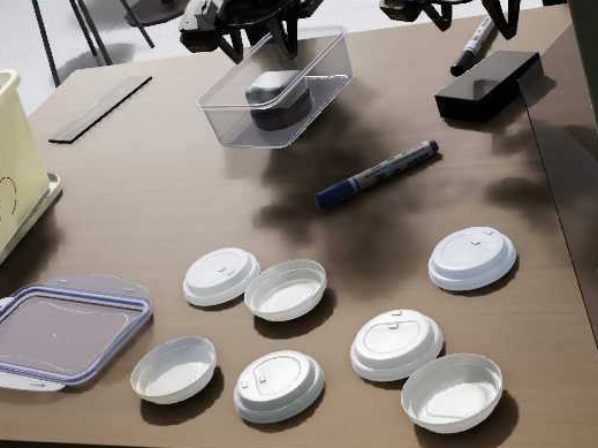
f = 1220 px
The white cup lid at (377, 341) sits 3.4 feet from the camera.
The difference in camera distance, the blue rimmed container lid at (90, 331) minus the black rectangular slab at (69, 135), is -1.5 feet.
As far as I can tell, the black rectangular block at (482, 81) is 4.4 feet from the camera.
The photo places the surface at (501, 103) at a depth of 4.4 feet.
